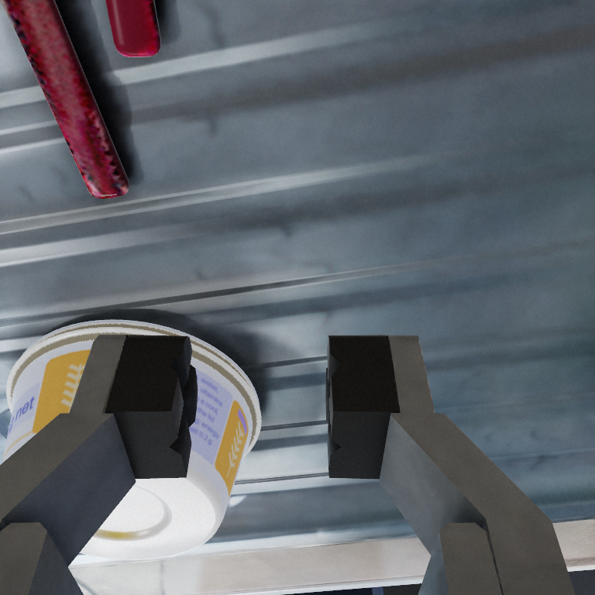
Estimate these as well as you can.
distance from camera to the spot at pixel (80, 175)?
20.0 cm.
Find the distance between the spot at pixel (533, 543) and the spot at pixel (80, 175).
17.6 cm.
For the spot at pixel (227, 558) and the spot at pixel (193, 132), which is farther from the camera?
The spot at pixel (227, 558).
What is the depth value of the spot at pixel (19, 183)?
20.2 cm.
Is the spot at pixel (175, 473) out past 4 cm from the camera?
Yes.
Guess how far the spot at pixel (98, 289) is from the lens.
23.3 cm.
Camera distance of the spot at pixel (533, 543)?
7.1 cm.
